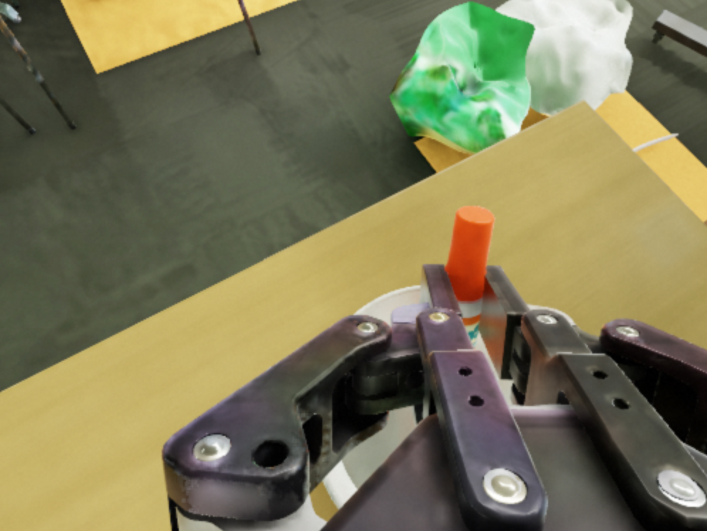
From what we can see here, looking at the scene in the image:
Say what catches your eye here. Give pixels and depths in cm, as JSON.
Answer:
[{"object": "green bag", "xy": [483, 68], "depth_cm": 111.1}]

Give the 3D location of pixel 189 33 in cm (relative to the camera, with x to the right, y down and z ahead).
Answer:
(-46.1, -65.8, 137.6)

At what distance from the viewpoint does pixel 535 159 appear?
32.3cm

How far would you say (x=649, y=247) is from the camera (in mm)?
297

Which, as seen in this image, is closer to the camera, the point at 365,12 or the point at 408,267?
the point at 408,267

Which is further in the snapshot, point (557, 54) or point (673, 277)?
point (557, 54)

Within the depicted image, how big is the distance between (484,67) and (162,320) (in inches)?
41.53

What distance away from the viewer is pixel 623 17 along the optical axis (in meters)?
1.191

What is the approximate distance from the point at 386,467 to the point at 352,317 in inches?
1.82

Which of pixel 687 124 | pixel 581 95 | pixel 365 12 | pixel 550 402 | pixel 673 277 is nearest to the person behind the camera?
pixel 550 402

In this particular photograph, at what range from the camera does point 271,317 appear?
281 millimetres

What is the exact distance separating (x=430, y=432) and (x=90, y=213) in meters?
1.242

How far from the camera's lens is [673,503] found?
2.61 inches

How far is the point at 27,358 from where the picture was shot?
1.030m

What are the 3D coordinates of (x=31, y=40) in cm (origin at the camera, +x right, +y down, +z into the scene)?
(-88.1, -62.1, 136.7)

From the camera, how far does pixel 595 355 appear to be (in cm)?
10.0

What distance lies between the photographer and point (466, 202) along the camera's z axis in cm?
31.0

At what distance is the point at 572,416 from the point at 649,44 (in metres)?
1.663
